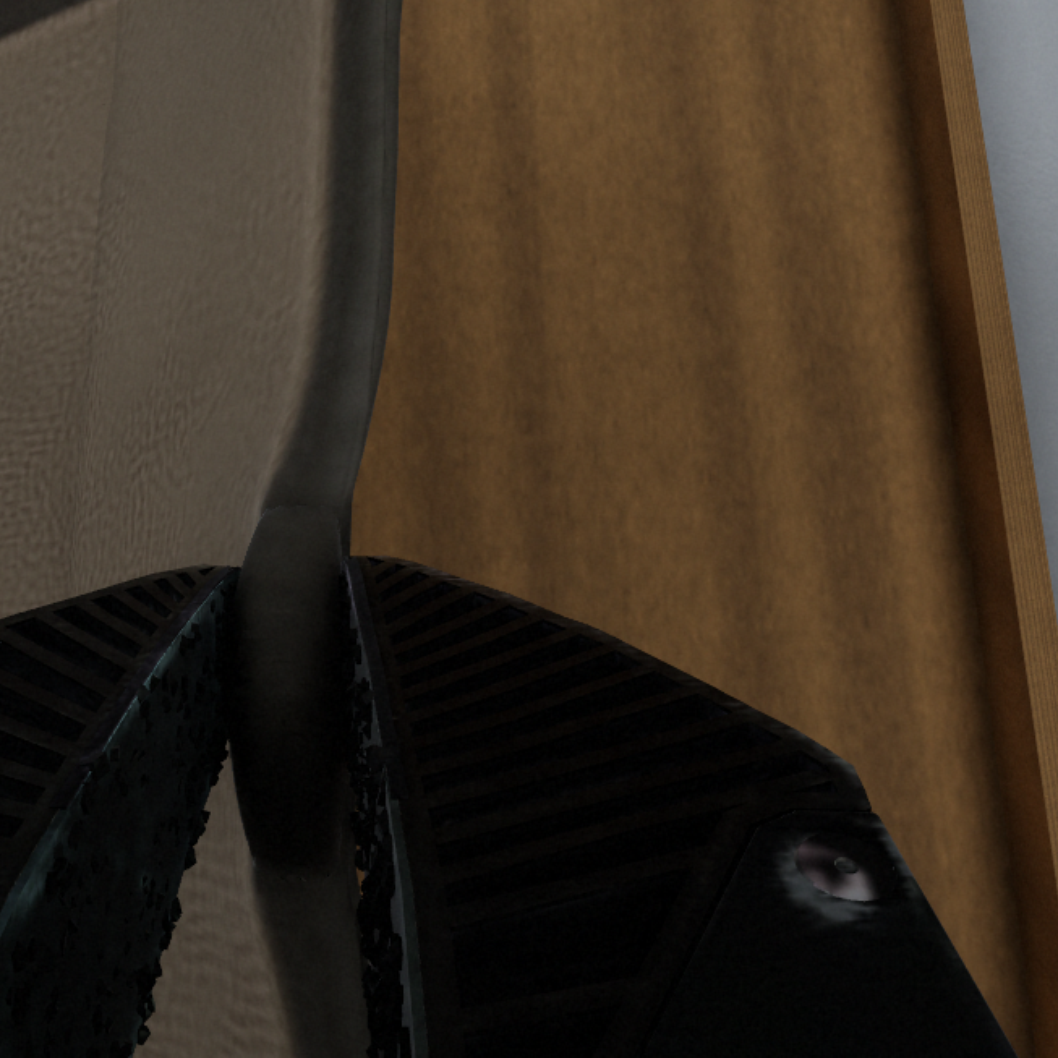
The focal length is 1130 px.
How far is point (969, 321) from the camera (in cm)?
25.6
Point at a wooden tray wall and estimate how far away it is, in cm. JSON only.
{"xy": [1037, 694], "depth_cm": 23.3}
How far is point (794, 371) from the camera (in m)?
0.269
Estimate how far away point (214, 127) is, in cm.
17.7
